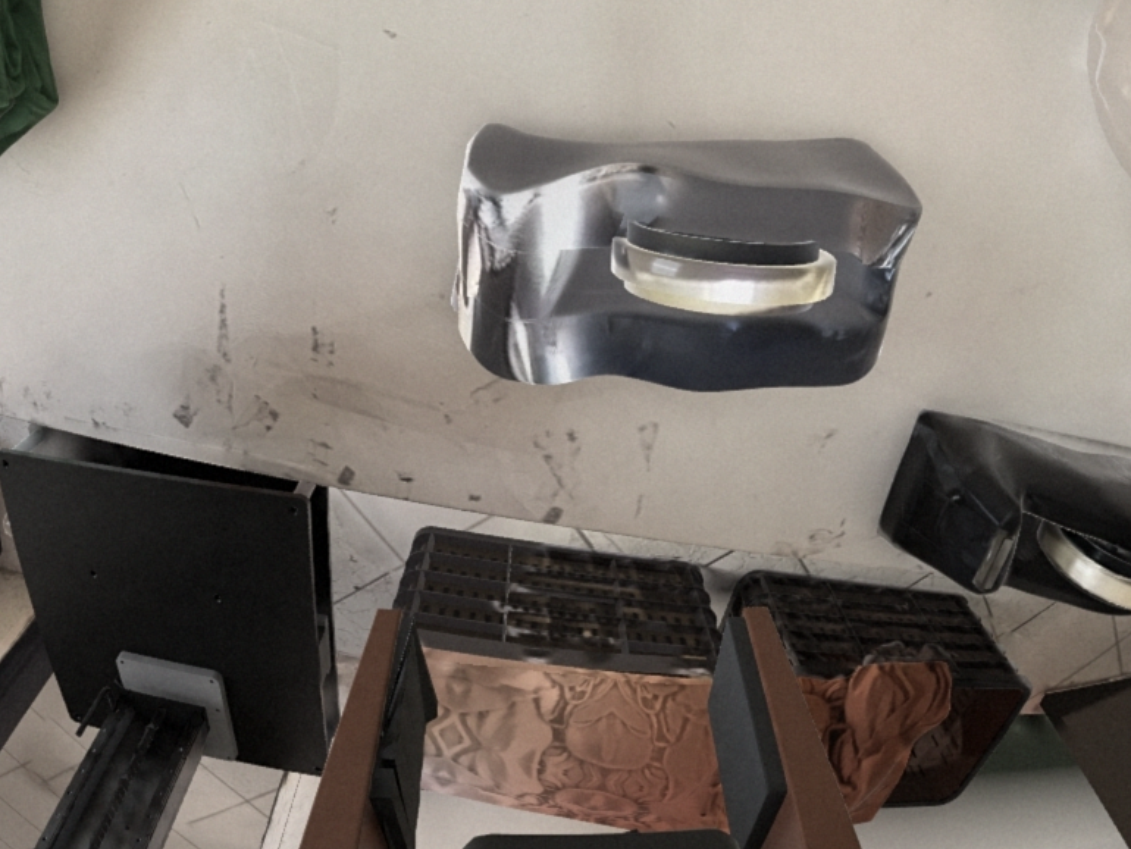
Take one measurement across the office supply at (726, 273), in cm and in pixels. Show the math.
Real span ≈ 8.1 cm
Edge pixels: (611, 260), (832, 285)
Apparent span = √((832 - 611)² + (285 - 260)²) = 222 px
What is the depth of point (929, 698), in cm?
105.8
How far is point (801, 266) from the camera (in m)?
0.253
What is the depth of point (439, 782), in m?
1.121
